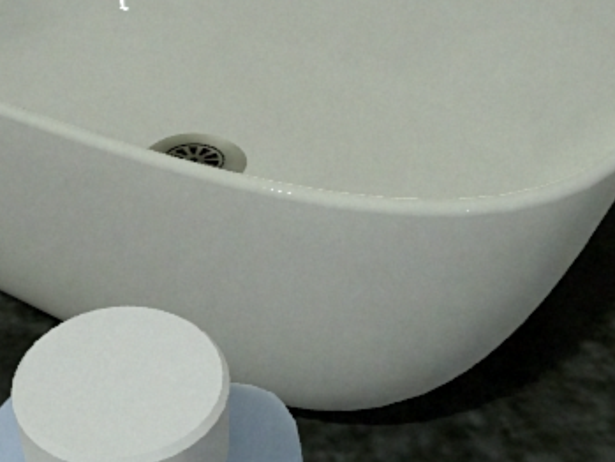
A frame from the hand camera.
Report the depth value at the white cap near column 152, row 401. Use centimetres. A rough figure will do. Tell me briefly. The white cap near column 152, row 401 sits about 10 centimetres away.
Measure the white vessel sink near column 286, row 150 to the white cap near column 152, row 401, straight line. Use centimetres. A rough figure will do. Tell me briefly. My estimate is 36 centimetres.
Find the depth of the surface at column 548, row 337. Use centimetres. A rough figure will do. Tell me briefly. 37 centimetres from the camera.
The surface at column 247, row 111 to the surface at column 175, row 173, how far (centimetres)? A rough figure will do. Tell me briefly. Roughly 28 centimetres.
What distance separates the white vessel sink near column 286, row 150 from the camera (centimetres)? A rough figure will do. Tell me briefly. Estimated at 46 centimetres.
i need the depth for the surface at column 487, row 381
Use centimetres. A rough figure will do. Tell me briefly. 34 centimetres or so.
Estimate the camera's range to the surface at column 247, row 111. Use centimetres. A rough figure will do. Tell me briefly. That's 50 centimetres.
